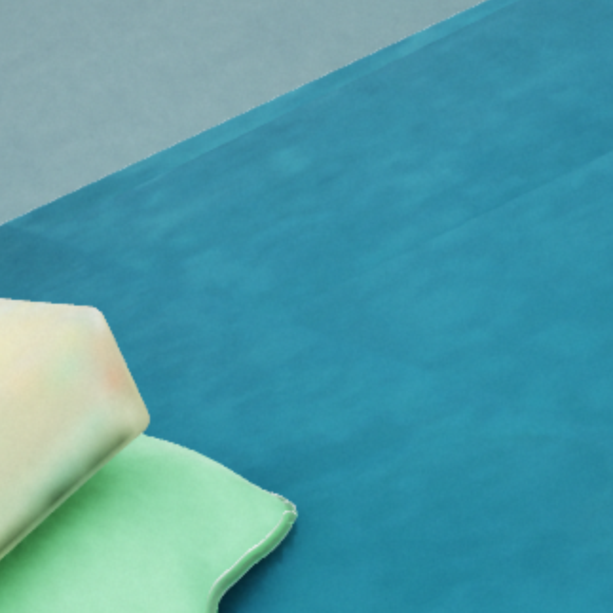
The distance between the lens and the point at (234, 520) is 44.3 cm.
A string stretched from the point at (82, 433) to the point at (177, 505) would measure 3.6 cm.
The estimated depth of the point at (0, 591) from the camera is 40.9 cm.
The distance from the point at (207, 530) to the point at (207, 591) is 1.7 cm.
In this image, the depth of the point at (207, 591) is roughly 42.4 cm.
The estimated depth of the point at (18, 528) from the camera is 39.9 cm.
From the lens, the point at (177, 505) is about 43.7 cm away.
The estimated depth of the point at (207, 530) from the camera is 43.7 cm.
